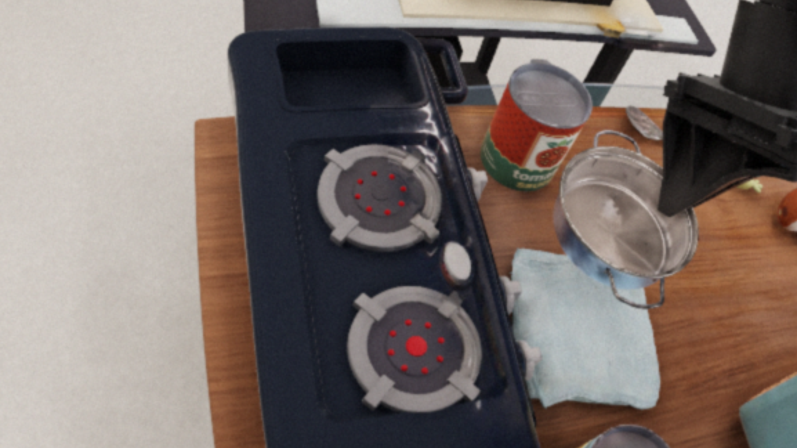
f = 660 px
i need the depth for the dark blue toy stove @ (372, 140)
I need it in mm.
Around 462mm
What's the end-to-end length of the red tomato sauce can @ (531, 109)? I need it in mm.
Around 103mm
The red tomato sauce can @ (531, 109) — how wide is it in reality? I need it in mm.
Around 63mm
